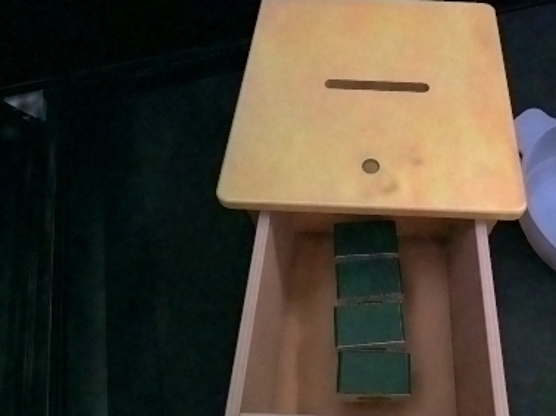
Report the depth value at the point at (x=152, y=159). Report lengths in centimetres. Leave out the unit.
38.5
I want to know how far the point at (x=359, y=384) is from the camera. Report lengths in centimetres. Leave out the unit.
24.7
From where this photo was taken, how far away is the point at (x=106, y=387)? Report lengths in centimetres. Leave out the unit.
32.2
